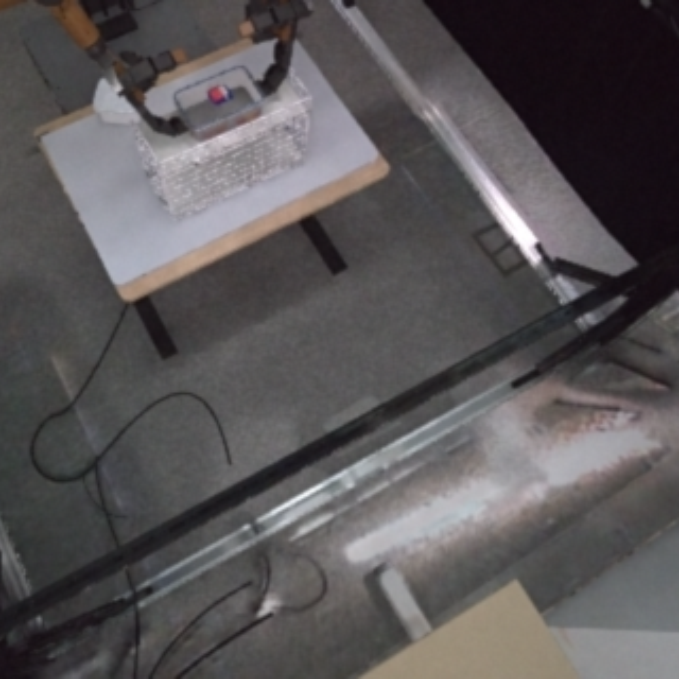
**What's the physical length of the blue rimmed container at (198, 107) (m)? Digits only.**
0.20

